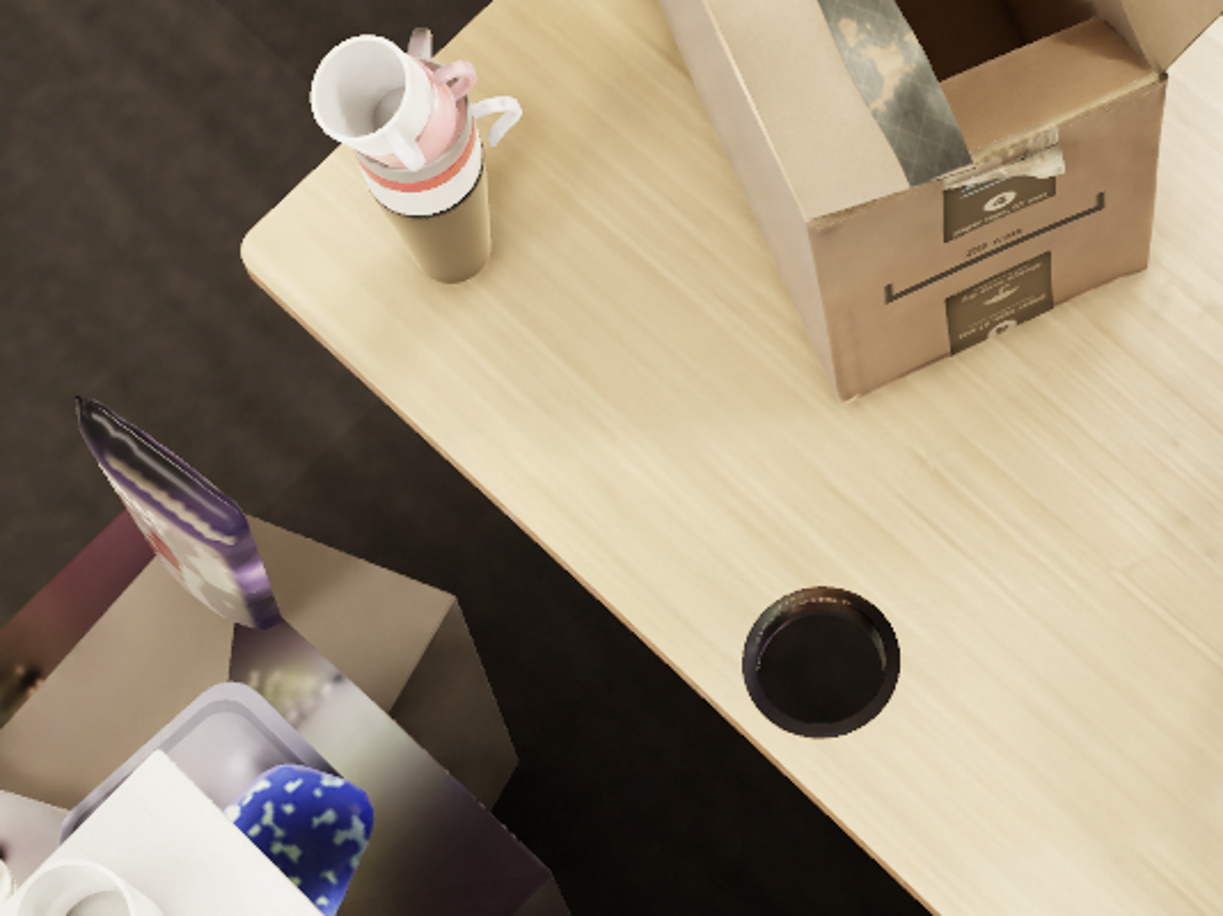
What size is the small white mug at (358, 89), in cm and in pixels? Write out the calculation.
Physical span ≈ 6.8 cm
Edge pixels: (316, 74), (428, 115)
Span in pixels = sqrt((428 - 316)^2 + (115 - 74)^2) = 119 px
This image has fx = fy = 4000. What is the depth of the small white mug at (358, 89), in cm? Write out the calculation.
Depth = focal length * physical span / span in pixels = 4000 * 6.8 / 119 = 228.6 cm
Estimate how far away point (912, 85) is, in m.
2.165
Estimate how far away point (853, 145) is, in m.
2.177
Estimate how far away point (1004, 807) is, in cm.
231.9
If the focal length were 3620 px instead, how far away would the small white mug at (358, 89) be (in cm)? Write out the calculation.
Depth = focal length * physical span / span in pixels = 3620 * 6.8 / 119 = 206.9 cm
